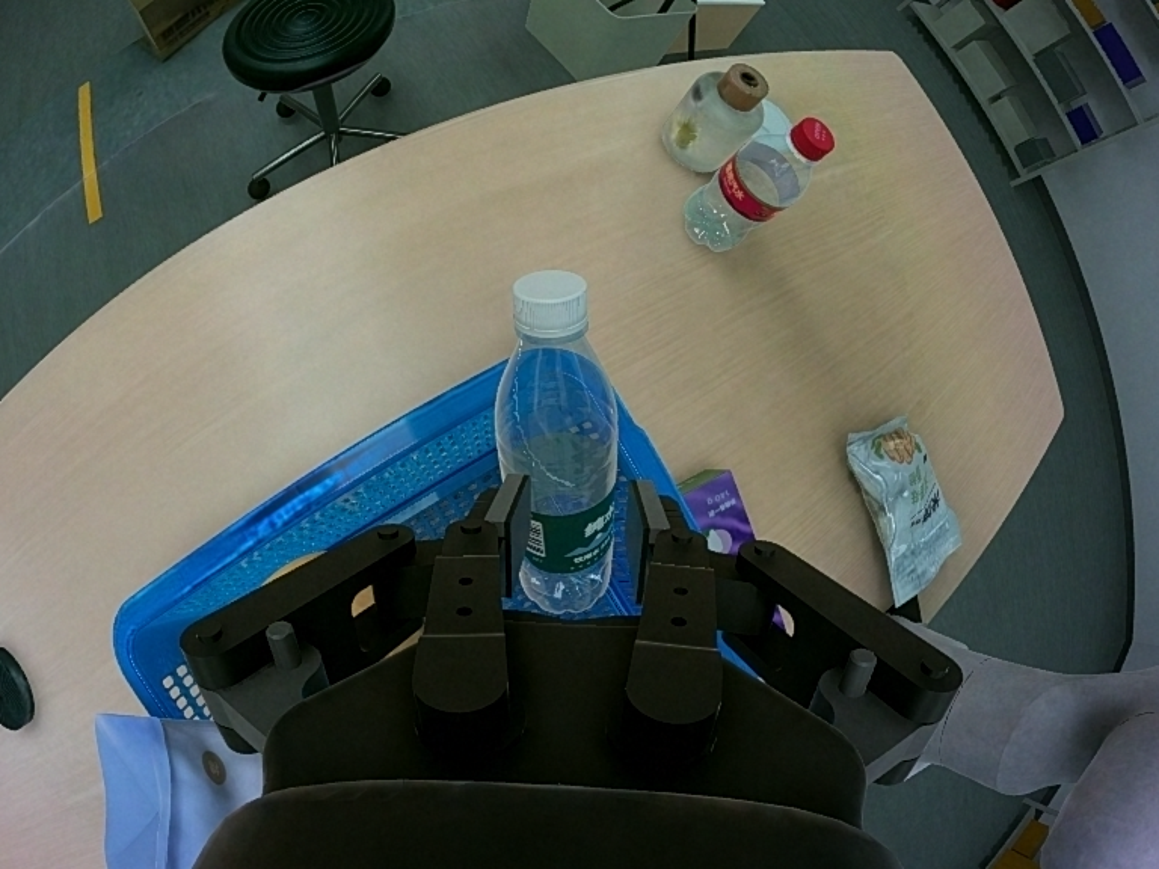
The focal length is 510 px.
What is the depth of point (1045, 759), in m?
0.217
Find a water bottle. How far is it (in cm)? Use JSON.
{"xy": [542, 402], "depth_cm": 21.9}
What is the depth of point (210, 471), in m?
0.312
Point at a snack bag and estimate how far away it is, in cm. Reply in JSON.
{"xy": [922, 524], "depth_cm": 44.0}
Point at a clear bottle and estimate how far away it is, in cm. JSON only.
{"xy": [716, 213], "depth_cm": 37.3}
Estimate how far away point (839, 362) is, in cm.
46.4
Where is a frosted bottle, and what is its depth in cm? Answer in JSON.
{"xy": [693, 119], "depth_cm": 37.2}
